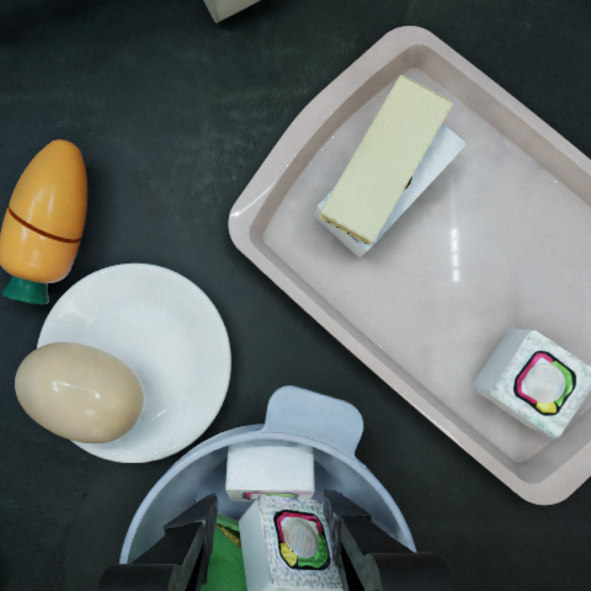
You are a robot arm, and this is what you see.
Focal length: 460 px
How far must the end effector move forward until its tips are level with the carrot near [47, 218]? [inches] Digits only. 0.7
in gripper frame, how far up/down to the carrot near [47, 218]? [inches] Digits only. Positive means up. +5.1
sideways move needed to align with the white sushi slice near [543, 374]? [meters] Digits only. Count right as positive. +0.127
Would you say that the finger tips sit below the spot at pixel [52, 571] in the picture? no
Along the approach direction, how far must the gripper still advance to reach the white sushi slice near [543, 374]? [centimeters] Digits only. 1.1
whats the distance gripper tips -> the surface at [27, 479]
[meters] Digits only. 0.131
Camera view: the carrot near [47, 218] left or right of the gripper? left
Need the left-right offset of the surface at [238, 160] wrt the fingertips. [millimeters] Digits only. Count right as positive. -17
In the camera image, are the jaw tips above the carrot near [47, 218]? no
